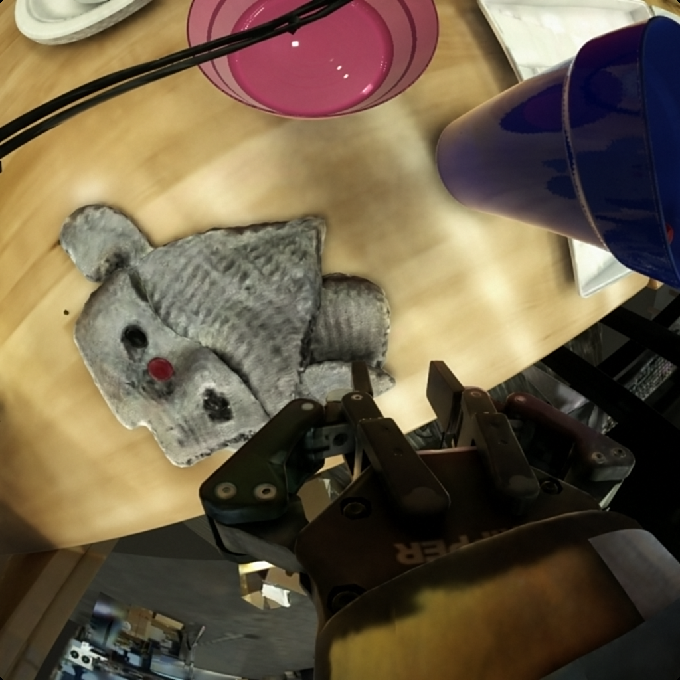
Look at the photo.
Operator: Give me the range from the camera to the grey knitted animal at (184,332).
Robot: roughly 189mm
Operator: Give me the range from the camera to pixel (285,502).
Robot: roughly 74mm
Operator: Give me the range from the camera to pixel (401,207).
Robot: roughly 183mm
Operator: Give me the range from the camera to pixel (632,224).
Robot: roughly 57mm
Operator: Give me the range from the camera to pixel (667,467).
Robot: roughly 380mm
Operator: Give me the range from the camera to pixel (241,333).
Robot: roughly 193mm
